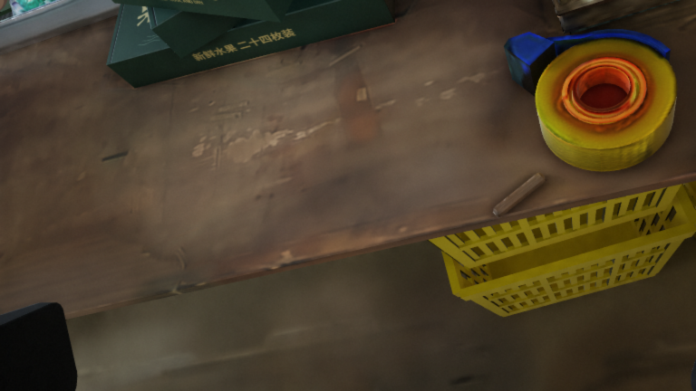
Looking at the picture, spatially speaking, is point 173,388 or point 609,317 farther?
point 173,388

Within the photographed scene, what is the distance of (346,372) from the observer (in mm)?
1410

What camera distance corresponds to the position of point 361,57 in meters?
0.815

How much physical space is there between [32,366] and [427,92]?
27.72 inches

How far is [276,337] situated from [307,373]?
12.9 centimetres

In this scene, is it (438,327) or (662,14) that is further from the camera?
(438,327)

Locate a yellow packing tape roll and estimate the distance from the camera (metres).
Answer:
(621,106), 0.584 metres

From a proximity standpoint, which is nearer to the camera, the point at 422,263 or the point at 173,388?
the point at 422,263

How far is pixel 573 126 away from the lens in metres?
0.601

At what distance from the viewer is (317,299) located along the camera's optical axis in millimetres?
1517

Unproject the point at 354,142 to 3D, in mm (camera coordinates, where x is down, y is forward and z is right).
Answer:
(-67, 761, 9)

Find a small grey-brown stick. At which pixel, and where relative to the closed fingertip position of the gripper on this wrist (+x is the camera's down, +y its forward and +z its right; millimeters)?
(526,188), offset (-28, 551, 184)

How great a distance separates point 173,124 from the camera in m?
0.902

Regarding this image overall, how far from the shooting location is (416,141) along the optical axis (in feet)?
2.385

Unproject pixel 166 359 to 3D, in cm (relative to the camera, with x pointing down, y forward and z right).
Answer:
(44.1, 161.6, -48.7)

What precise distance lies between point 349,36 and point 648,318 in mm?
851

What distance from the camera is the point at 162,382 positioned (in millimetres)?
1592

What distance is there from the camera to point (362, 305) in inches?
57.63

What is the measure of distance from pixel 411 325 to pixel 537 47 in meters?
0.886
